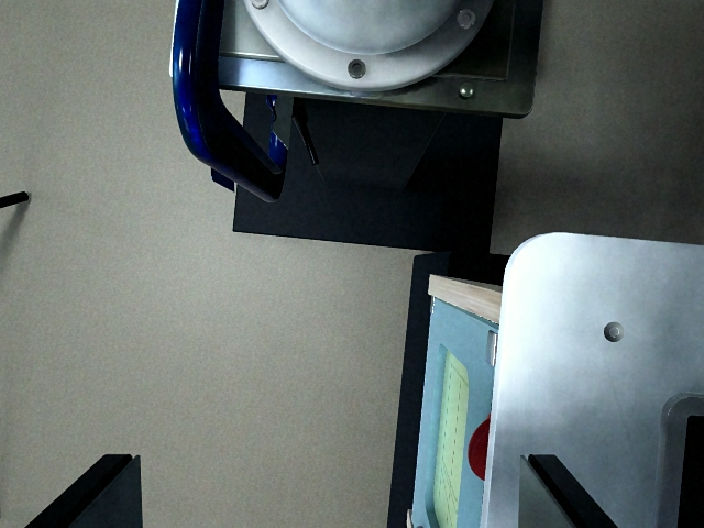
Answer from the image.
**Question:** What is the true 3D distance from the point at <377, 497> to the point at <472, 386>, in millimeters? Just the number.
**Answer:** 778

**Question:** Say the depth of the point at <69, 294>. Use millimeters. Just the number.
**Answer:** 1009

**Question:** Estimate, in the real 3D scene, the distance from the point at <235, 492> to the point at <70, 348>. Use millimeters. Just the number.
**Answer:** 450

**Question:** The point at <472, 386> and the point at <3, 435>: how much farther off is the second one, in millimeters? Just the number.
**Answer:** 688

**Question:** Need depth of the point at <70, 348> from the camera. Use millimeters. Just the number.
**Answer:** 1009

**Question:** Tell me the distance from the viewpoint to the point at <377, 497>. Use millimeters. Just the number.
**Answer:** 995

